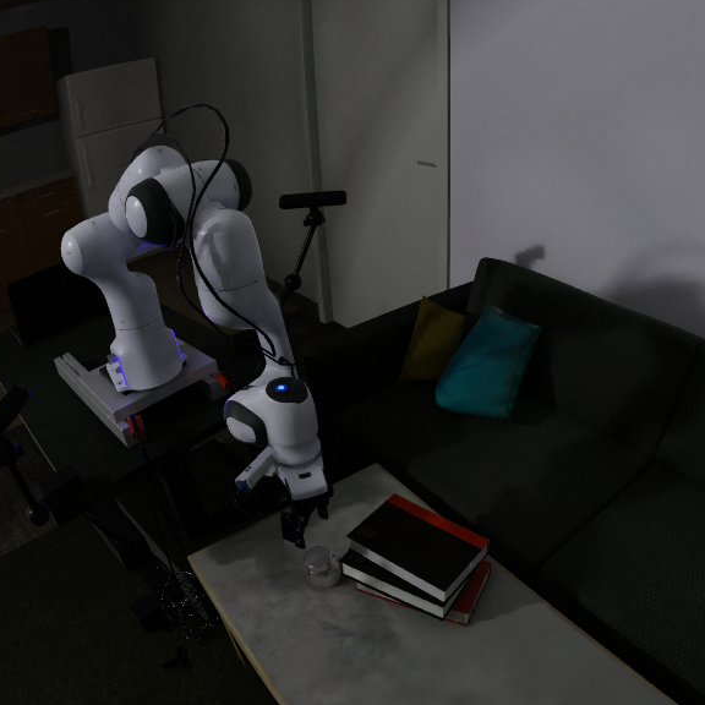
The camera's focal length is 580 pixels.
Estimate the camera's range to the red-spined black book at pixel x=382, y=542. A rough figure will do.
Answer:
1.1 meters
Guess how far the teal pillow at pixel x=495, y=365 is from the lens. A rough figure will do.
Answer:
1.6 meters
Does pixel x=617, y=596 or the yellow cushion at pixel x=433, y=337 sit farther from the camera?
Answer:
The yellow cushion at pixel x=433, y=337
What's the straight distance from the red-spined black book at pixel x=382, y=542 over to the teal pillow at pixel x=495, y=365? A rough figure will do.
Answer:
0.7 meters
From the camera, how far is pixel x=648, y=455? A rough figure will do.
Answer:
1.5 meters
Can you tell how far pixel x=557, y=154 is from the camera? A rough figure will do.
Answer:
1.7 meters
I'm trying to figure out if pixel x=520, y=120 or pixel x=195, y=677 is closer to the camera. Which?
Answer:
Pixel x=195, y=677
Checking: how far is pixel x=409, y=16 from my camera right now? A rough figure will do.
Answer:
2.1 meters
